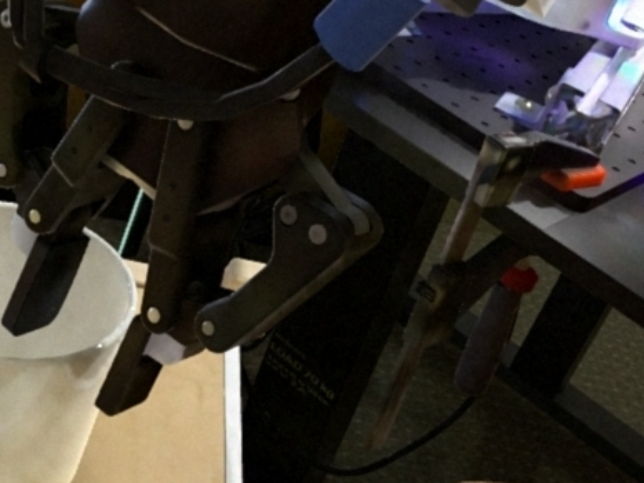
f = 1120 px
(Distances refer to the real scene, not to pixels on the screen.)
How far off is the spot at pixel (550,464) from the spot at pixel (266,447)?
0.817 meters.

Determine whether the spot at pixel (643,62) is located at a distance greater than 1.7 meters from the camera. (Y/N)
N.

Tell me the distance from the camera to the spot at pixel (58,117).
0.360 meters.

